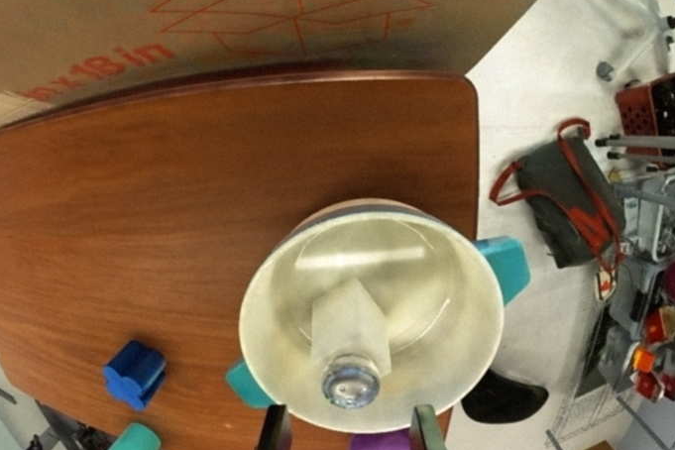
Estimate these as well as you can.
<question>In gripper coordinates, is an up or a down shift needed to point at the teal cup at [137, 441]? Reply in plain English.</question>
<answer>Go down.</answer>
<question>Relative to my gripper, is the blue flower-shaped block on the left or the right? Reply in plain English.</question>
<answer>Looks like left.</answer>
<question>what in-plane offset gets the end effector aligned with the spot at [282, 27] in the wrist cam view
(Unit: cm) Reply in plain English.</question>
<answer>Move 4 centimetres left and 17 centimetres up.</answer>
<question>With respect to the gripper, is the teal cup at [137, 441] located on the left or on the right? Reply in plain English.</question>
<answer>Left.</answer>
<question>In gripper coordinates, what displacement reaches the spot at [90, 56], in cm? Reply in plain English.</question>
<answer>It's 17 centimetres left, 17 centimetres up and 7 centimetres forward.</answer>
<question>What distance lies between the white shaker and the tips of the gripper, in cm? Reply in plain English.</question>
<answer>I estimate 4 centimetres.</answer>
